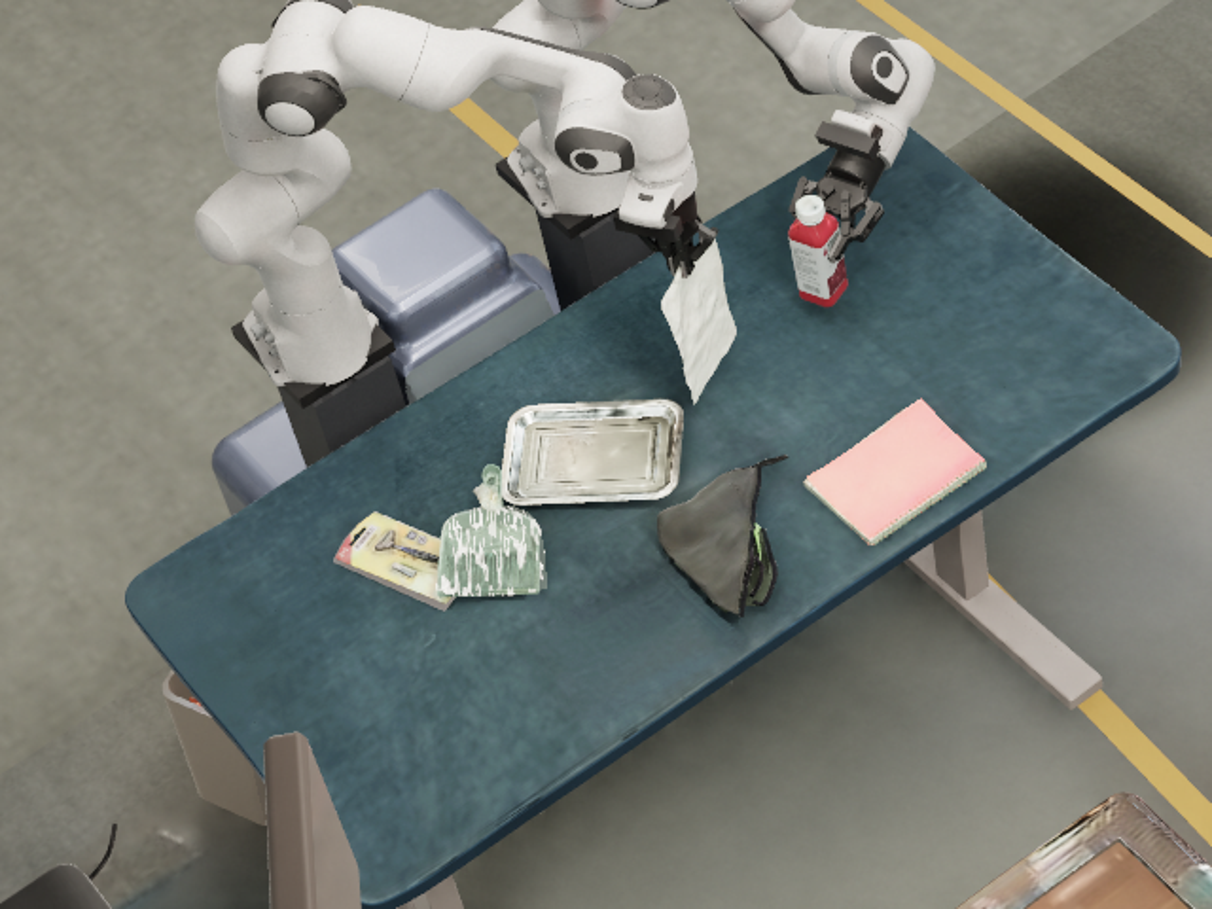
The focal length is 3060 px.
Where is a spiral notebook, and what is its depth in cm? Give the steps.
Position in the image: (889, 493)
Opposite edges: (835, 515), (954, 432)
Span in the image = sqrt((954 - 835)**2 + (515 - 432)**2) = 145 px
True span ~ 21.5 cm
Distance from the camera = focal length * true span / span in the image = 3060 * 21.5 / 145 = 453.7 cm
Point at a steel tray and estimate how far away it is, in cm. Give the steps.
Position in the image: (584, 470)
Opposite edges: (503, 455), (681, 448)
Span in the image = sqrt((681 - 503)**2 + (455 - 448)**2) = 178 px
True span ~ 26.0 cm
Distance from the camera = focal length * true span / span in the image = 3060 * 26.0 / 178 = 447.0 cm
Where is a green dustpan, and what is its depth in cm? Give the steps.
Position in the image: (474, 557)
Opposite edges: (441, 531), (539, 528)
Span in the image = sqrt((539 - 441)**2 + (531 - 528)**2) = 98 px
True span ~ 13.9 cm
Distance from the camera = focal length * true span / span in the image = 3060 * 13.9 / 98 = 434.0 cm
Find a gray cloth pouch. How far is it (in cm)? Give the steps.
Position in the image: (718, 553)
Opposite edges: (657, 525), (766, 536)
Span in the image = sqrt((766 - 657)**2 + (536 - 525)**2) = 110 px
True span ~ 15.5 cm
Distance from the camera = focal length * true span / span in the image = 3060 * 15.5 / 110 = 431.2 cm
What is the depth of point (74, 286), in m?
5.939
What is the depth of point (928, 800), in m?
4.862
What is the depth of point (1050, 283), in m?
4.515
